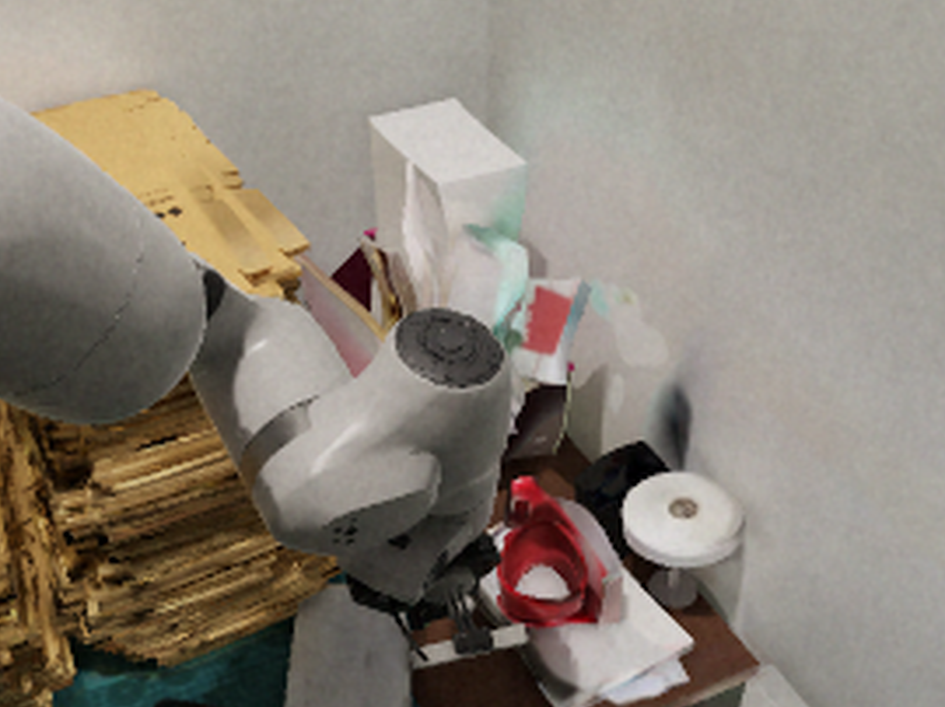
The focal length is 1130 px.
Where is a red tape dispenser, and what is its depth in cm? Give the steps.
Location: (533, 516)
Opposite edges: (560, 497), (560, 625)
Size in pixels = 625 - 497 = 128 px
Actual size ≈ 12.5 cm
Distance from the camera = focal length × actual size / size in pixels = 1130 × 12.5 / 128 = 110.4 cm
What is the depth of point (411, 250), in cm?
119.9
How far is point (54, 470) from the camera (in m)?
0.93
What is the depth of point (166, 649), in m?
1.04
